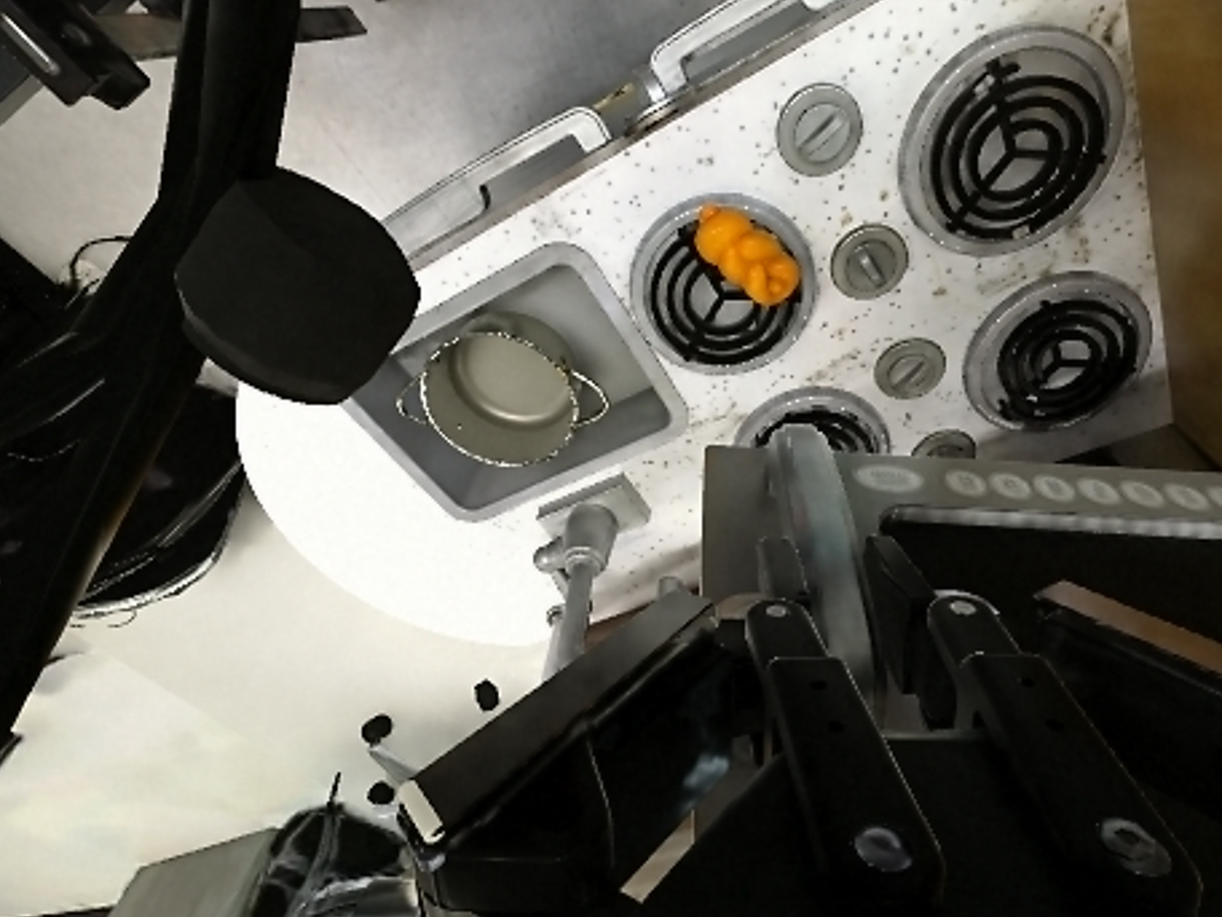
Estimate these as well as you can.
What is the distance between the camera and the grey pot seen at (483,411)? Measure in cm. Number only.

61.3

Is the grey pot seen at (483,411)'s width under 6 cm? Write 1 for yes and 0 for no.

0

